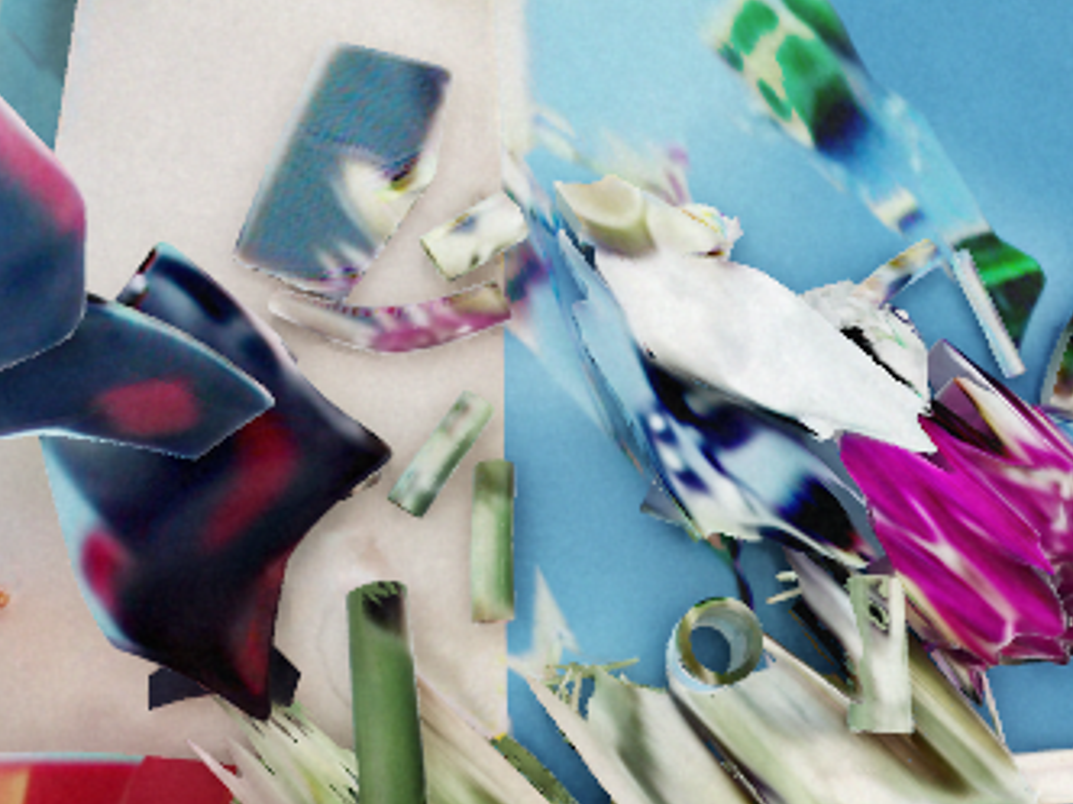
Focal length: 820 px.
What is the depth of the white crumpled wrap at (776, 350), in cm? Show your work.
True size ≈ 13.2 cm
Endpoints: (636, 327), (926, 375)
Apparent size = sqrt((926 - 636)^2 + (375 - 327)^2) = 294 px
Distance from the camera = focal length * true size / apparent size = 820 * 13.2 / 294 = 36.8 cm
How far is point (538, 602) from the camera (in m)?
0.349
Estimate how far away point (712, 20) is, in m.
0.485
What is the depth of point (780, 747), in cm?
32.2
